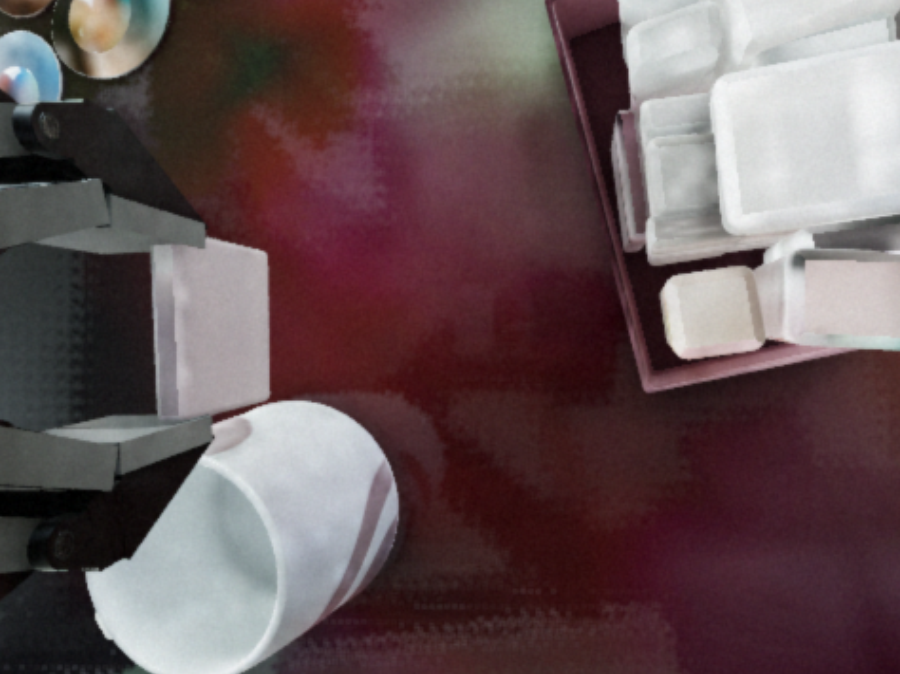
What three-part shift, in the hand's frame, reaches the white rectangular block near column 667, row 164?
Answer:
12.8 cm right, 4.8 cm up and 4.5 cm forward in the gripper frame.
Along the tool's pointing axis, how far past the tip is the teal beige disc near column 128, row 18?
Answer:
Close to 16.6 cm.
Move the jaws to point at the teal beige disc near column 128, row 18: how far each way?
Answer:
I'd say 11.3 cm left and 15.8 cm up.
